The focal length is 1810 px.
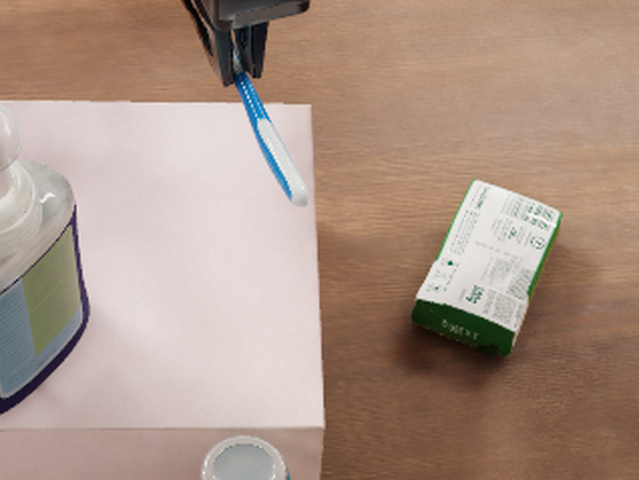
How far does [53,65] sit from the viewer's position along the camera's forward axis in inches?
41.41

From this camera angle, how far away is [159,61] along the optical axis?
105.8 centimetres

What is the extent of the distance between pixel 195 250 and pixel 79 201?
0.205ft

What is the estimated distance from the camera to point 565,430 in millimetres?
930

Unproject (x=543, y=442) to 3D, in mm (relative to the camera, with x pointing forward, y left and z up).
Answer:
(926, -116, -105)

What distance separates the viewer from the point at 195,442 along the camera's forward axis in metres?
0.824

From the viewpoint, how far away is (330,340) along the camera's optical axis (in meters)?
0.955

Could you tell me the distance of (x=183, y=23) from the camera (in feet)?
3.528

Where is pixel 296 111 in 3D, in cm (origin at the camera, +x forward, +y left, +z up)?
(92.1, 1.1, 6.5)

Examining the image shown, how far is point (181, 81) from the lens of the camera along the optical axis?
1.050 meters

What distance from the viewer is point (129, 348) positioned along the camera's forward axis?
0.836 metres

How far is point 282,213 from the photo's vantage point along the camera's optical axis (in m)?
0.884

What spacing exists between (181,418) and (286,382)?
0.167 ft

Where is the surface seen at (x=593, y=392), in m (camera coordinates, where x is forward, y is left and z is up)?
(0.944, -0.145, -0.080)
